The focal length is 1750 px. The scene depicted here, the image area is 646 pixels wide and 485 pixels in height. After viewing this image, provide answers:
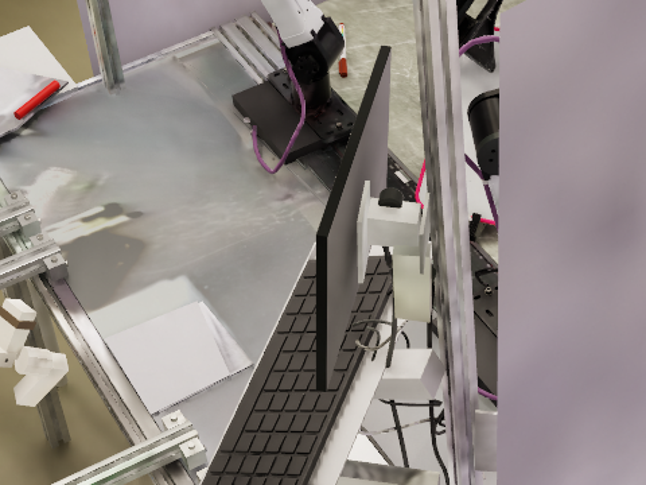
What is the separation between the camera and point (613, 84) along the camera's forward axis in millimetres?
1685

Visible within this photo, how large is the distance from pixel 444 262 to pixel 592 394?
0.30 meters

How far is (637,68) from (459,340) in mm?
373

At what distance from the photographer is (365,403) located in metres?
1.91

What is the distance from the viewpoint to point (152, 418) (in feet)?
7.95

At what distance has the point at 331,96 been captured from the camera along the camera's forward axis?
2809 millimetres

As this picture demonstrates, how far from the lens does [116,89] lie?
2.93 m

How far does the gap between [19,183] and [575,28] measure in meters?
1.39

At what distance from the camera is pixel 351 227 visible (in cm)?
171.2

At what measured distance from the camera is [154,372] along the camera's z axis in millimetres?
2464

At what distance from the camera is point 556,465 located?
203.9 cm

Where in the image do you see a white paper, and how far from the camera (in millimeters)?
(176, 340), 2503 millimeters

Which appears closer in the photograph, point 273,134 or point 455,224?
point 455,224

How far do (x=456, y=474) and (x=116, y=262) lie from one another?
76.7 centimetres

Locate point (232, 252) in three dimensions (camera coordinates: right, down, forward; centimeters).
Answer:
(-13.6, 1.5, 262.3)

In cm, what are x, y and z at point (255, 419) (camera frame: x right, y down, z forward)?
(-7.6, 19.8, 195.6)

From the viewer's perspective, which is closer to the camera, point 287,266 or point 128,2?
point 287,266

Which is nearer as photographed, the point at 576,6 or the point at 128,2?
the point at 576,6

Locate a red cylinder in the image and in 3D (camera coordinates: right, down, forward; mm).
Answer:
(37, 97), at (-474, -240, 2895)
